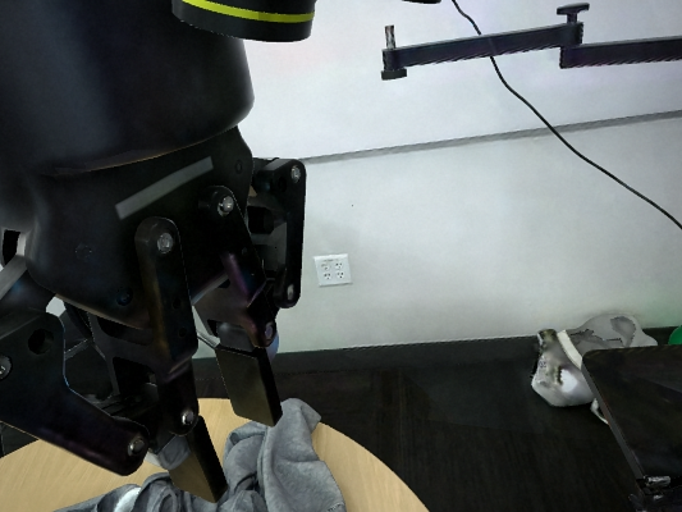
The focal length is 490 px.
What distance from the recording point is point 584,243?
160.7cm

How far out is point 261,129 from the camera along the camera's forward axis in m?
1.46

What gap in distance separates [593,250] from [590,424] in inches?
21.78

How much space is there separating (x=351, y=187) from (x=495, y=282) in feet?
1.97

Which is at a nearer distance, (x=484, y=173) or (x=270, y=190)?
(x=270, y=190)

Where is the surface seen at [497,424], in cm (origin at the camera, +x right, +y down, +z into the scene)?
(51.2, 55.2, 163.4)

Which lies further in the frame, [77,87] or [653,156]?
[653,156]

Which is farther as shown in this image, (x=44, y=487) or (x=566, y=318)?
(x=566, y=318)

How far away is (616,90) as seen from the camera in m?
1.34

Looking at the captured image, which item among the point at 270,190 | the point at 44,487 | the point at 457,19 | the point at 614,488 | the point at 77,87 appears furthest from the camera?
the point at 614,488

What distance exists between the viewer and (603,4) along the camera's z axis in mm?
1244

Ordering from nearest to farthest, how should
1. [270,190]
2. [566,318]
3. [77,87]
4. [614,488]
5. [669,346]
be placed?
[77,87]
[270,190]
[669,346]
[614,488]
[566,318]

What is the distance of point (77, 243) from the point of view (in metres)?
0.12

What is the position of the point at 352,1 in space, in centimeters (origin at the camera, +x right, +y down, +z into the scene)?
(2.9, -65.5, 127.6)

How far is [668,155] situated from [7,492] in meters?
1.74

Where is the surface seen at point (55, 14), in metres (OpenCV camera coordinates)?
(-0.054, -0.045, 0.092)

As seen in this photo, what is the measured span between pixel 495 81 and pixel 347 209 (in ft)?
1.88

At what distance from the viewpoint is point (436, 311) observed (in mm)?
1782

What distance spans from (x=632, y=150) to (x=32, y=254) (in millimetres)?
1646

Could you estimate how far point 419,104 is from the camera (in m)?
1.40

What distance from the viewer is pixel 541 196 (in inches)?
60.47

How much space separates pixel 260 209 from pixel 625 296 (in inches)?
70.83

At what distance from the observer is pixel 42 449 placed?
0.81 metres
